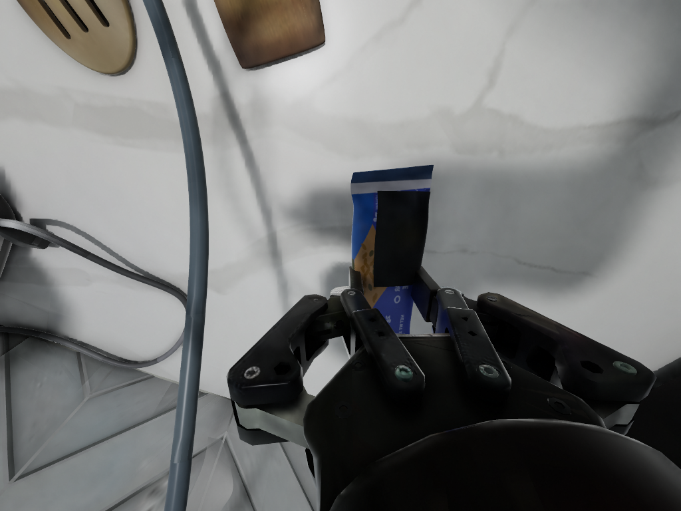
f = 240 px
Question: With the point at (454,379) as zero, what's the depth of the cord at (185,413) in cm?
Answer: 2.7 cm.

Question: I want to know how far the wooden spatula at (108,42) is from the camera. Measure in cm.
Answer: 14.6 cm.

Question: Camera-to-point at (31,378) range in cm?
Answer: 24.0 cm.

Question: What depth would a depth sensor at the camera report for the point at (263,325) in cm?
Answer: 26.5 cm.

Question: Now find how far the cord at (185,413) is from the wooden spatula at (108,42). Measure in cm.
Answer: 21.4 cm.

Question: Range to the point at (528,281) in cm?
Answer: 24.6 cm.

